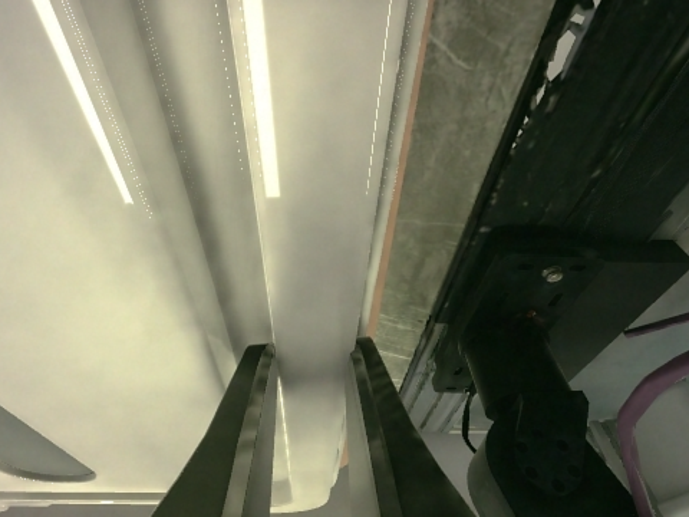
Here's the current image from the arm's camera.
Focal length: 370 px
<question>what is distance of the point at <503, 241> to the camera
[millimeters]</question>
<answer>The point at <503, 241> sits about 281 millimeters away.</answer>
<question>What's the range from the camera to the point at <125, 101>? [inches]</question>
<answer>About 1.6 inches.</answer>
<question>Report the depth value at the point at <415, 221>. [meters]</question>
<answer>Depth: 0.270 meters.</answer>
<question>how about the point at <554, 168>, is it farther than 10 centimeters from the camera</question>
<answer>yes</answer>
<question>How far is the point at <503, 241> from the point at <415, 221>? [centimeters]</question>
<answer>I get 6.7 centimeters.</answer>
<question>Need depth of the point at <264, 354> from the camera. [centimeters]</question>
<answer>7.5 centimeters or so.</answer>
